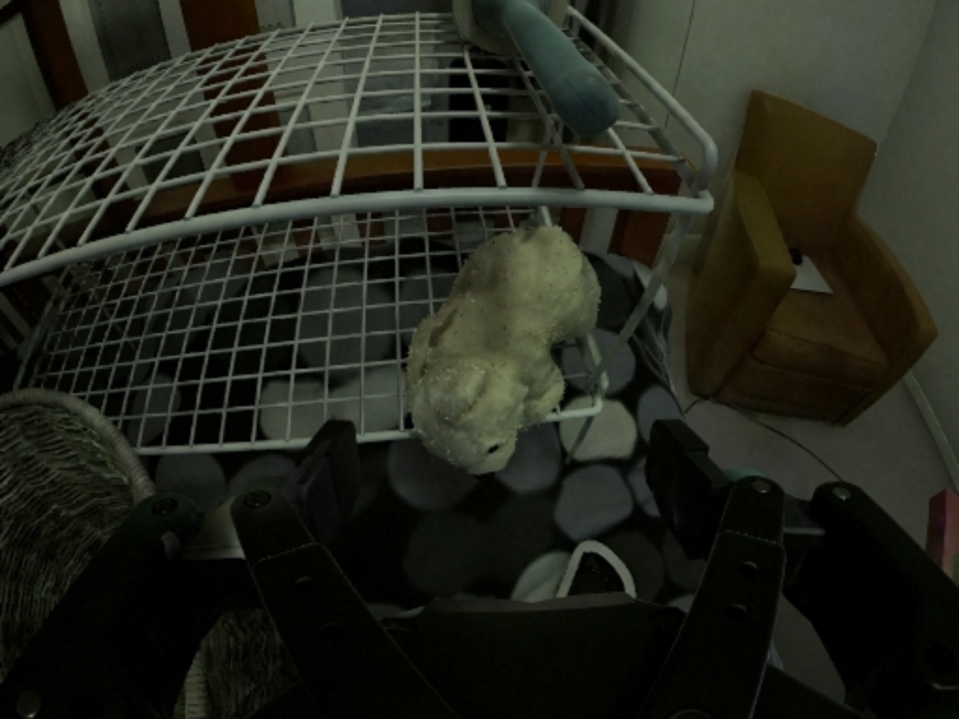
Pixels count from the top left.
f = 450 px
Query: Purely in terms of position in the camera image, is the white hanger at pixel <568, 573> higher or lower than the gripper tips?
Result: Lower.
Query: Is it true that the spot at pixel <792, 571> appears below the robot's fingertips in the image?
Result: Yes.
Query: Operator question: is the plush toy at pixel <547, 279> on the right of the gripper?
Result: Yes.
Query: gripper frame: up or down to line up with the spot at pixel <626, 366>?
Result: Down.
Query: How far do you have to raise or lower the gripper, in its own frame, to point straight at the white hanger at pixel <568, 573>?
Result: Down by 23.0 cm.
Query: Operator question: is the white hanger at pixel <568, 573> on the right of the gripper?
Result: Yes.
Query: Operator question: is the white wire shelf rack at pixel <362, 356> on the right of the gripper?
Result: No.
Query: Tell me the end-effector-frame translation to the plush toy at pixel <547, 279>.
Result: Right by 3.3 cm; up by 2.6 cm; forward by 14.6 cm.
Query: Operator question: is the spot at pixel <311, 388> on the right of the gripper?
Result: No.
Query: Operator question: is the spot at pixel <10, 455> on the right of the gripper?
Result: No.
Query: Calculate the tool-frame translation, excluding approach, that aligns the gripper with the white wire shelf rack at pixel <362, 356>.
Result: Left by 9.3 cm; down by 3.4 cm.
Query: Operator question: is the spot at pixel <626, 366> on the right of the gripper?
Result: Yes.
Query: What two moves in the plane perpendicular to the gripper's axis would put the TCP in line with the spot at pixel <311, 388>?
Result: Left by 19.4 cm; down by 11.4 cm.
